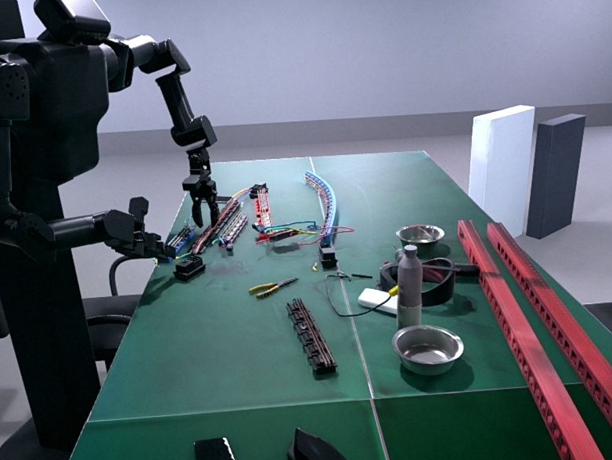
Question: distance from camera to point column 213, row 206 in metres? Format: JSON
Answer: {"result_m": 2.04}

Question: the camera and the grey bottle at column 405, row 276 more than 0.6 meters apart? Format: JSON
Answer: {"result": true}

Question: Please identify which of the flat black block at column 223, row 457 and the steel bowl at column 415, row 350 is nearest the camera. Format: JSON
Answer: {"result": "flat black block"}

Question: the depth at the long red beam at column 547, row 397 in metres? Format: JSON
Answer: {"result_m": 1.13}

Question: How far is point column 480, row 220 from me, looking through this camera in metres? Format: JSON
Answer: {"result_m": 2.16}

